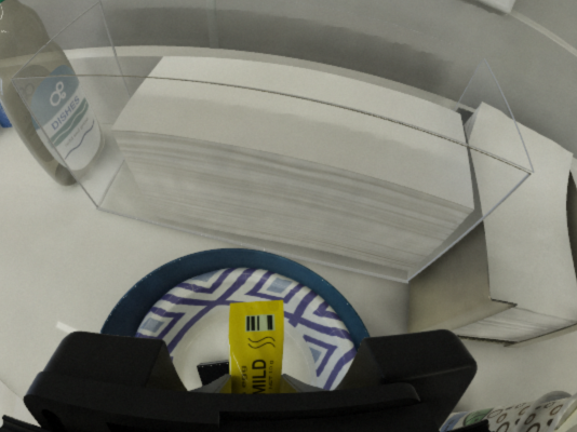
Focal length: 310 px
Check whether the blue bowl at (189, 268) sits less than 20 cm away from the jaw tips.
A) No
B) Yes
B
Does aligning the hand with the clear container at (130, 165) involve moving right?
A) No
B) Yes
A
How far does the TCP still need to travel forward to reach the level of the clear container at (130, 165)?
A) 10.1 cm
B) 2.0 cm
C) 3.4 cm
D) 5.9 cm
A
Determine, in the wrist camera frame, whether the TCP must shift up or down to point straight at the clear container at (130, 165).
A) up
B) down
A
